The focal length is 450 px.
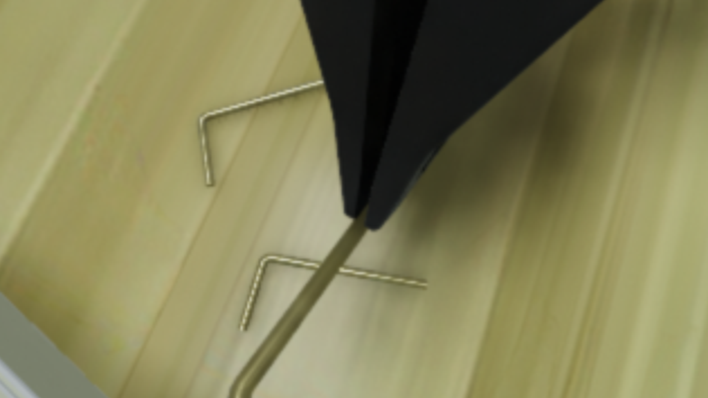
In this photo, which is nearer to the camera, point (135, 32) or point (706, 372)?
point (706, 372)

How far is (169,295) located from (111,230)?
1.76 inches

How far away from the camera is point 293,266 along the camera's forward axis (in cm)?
21.3

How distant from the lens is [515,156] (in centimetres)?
22.4

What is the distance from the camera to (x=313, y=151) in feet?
0.752

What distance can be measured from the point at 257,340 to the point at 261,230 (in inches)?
2.02

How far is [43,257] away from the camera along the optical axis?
0.223 meters

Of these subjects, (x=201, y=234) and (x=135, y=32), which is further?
(x=135, y=32)

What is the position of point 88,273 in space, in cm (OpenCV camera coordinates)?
(-12.6, 3.6, 22.0)

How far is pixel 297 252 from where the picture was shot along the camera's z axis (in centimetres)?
21.8

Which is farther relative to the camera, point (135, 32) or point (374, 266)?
point (135, 32)

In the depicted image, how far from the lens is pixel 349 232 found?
4.31 inches

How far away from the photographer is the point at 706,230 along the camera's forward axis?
0.694 feet

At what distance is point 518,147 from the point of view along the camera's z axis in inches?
8.87

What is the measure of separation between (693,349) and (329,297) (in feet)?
0.551

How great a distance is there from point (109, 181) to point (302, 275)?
0.109m

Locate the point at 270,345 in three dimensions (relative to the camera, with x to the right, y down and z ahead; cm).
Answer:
(-1.7, 3.0, 9.2)
